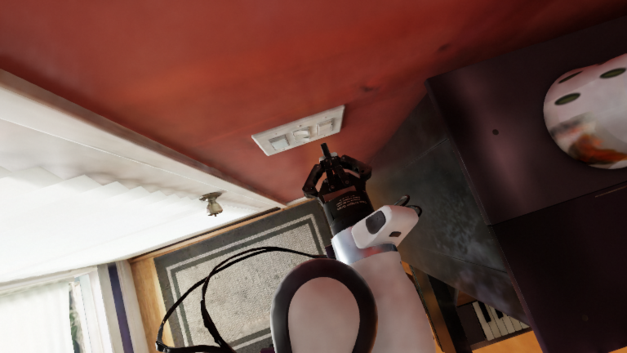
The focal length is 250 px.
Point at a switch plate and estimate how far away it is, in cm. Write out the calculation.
Position in the image: (287, 130)
Opposite edges: (258, 145), (342, 117)
Apparent size = sqrt((342 - 258)^2 + (145 - 117)^2) = 89 px
True size: about 16.7 cm
Distance = focal length * true size / apparent size = 250 * 16.7 / 89 = 46.9 cm
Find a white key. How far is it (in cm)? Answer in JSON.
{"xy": [482, 320], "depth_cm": 81.2}
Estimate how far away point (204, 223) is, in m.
1.102
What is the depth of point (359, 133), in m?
0.639
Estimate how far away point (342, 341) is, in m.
0.207
